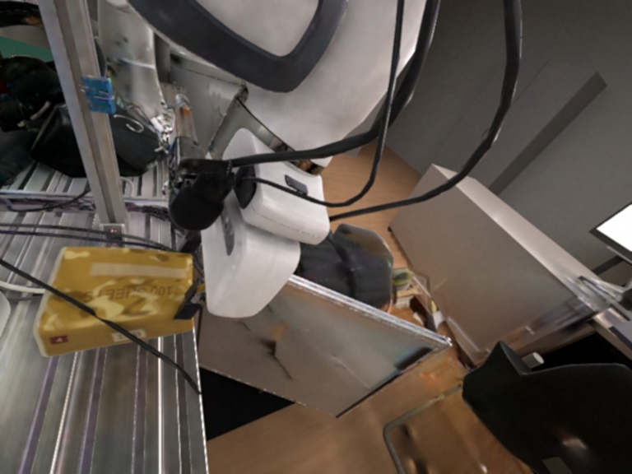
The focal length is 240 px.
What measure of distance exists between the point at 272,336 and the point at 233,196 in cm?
57.3

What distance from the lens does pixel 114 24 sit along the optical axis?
60.5 cm

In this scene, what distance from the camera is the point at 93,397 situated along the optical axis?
25.7 cm

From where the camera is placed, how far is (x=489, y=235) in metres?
1.399

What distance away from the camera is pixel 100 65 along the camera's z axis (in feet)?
1.711

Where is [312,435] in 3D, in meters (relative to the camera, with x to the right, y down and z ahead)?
(-0.014, 0.760, 0.906)

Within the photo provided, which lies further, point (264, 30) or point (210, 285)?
point (210, 285)

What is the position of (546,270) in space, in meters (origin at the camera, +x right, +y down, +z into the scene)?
(1.100, 0.159, 1.132)

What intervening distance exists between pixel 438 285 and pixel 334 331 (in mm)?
1363

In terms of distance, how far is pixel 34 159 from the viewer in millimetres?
470

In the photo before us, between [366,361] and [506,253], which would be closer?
[366,361]

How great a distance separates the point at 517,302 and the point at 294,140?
5.069 feet

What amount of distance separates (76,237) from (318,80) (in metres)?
0.416

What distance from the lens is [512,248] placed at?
4.190 ft

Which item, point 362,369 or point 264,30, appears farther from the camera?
point 362,369

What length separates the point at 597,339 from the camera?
1082mm

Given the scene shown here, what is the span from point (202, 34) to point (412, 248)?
203.2 centimetres

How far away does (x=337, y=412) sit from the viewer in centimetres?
86.0

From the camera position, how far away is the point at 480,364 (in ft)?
4.388

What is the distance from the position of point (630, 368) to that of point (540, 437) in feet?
3.050

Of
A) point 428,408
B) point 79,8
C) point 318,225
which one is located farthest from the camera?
point 428,408

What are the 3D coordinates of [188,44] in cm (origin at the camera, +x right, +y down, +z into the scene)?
(-6.2, -9.4, 11.5)

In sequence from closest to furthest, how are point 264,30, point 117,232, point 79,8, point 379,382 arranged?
1. point 264,30
2. point 79,8
3. point 117,232
4. point 379,382
